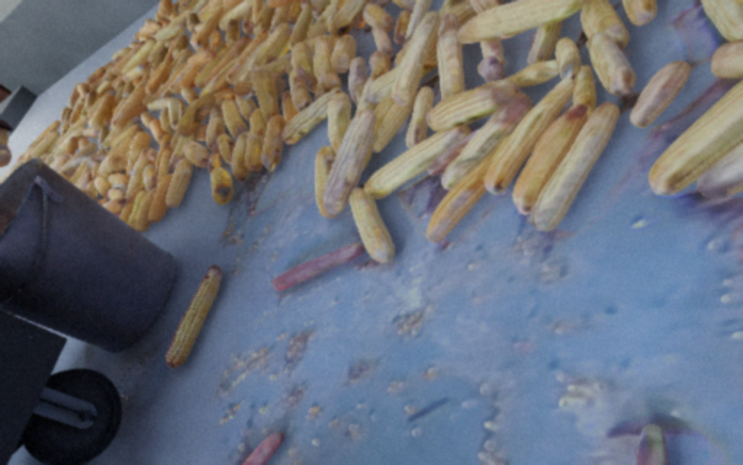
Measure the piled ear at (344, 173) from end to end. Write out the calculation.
True span: about 20.1 cm
Opposite edges: (329, 213), (370, 110)
Span in pixels = sqrt((370 - 329)^2 + (213 - 110)^2) = 111 px
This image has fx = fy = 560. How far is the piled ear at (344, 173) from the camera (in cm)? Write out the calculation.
Depth = focal length * true span / span in pixels = 560 * 20.1 / 111 = 101.4 cm
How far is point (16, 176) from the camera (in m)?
1.218
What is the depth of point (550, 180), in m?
0.721
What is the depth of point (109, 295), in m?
1.145
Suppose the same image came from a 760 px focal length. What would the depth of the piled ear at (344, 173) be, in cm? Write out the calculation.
Depth = focal length * true span / span in pixels = 760 * 20.1 / 111 = 137.6 cm
